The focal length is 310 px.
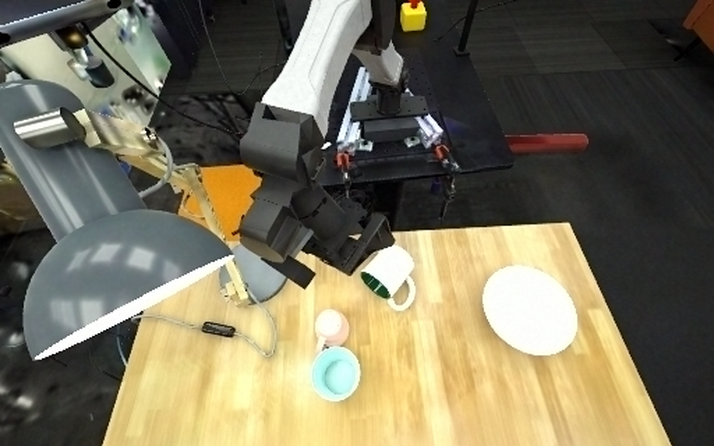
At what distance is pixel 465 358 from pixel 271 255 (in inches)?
15.82

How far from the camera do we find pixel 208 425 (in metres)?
0.51

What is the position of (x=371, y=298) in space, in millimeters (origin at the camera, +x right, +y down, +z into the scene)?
(29, 151, 605)

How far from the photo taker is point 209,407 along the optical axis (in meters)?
0.52

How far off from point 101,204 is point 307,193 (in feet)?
0.68

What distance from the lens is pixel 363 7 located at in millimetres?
359

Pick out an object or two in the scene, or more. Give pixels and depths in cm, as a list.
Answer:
- mint green cup (338, 379): 53.1 cm
- desk lamp (109, 279): 17.5 cm
- pink cup (328, 322): 52.0 cm
- white mug (386, 271): 55.6 cm
- white bowl (513, 312): 57.7 cm
- emergency stop button box (410, 17): 102.8 cm

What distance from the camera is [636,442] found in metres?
0.48

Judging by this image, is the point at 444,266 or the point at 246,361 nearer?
the point at 246,361

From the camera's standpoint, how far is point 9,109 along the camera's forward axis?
20.1 cm

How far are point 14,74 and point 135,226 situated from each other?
0.16 m

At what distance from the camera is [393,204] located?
39.80 inches

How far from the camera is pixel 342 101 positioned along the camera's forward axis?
2.918 feet

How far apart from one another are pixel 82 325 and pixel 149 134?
18.2 centimetres

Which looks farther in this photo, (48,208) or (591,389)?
(591,389)

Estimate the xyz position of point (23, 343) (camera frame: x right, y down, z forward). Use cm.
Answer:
(-139.2, 50.3, 127.2)

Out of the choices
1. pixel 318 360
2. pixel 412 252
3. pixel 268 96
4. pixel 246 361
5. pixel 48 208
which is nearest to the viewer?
pixel 48 208

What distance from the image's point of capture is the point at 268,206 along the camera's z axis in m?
0.34
